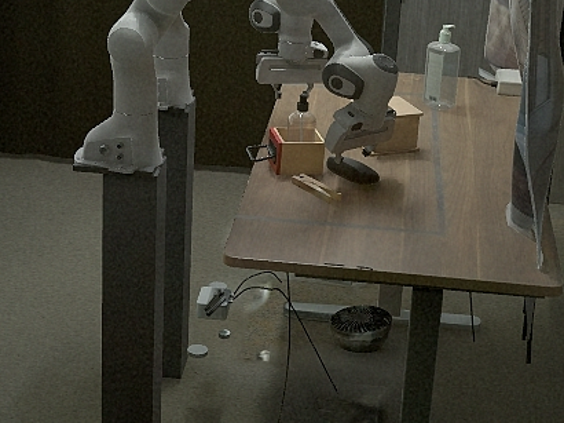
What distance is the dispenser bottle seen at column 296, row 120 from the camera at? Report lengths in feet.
11.2 feet
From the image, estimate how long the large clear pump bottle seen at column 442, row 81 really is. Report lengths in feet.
0.7 feet
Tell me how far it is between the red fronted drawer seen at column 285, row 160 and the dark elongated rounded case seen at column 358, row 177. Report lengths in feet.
0.6 feet
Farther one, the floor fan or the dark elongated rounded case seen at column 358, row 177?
the floor fan
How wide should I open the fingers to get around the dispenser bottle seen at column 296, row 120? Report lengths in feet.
0.2 feet
